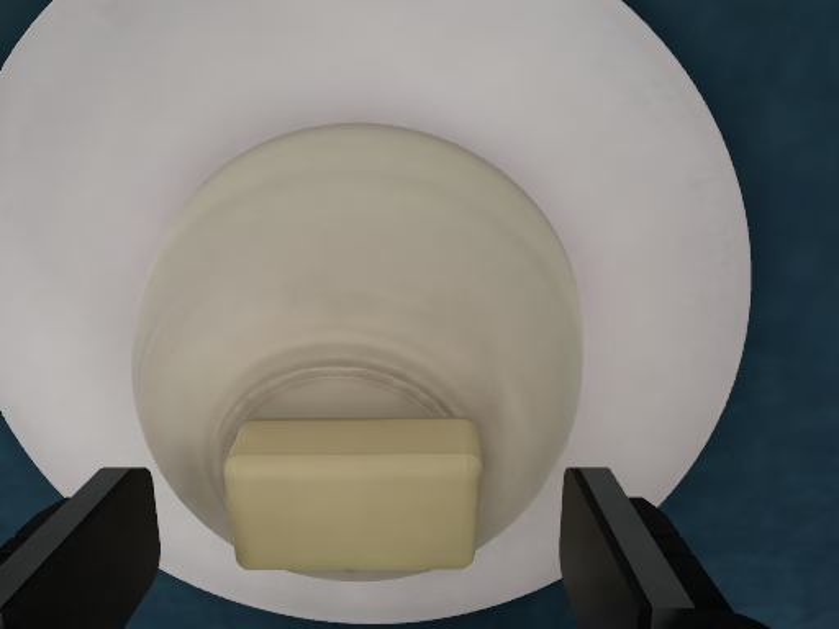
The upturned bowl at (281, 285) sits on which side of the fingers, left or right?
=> left
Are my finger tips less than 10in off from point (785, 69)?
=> Yes.
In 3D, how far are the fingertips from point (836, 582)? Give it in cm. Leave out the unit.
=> 20.2
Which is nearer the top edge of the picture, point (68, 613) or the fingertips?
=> The fingertips.
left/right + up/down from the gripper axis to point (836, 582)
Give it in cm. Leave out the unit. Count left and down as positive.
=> (-15.9, 8.5)
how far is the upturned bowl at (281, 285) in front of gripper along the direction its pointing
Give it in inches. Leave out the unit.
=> 0.4
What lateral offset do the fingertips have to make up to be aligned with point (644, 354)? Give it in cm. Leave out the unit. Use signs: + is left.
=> -7.2
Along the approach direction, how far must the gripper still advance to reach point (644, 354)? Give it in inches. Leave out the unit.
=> 2.5
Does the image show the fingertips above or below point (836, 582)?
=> Above.
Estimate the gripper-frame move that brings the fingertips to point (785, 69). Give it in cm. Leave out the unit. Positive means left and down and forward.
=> (-9.9, -8.2, 6.0)
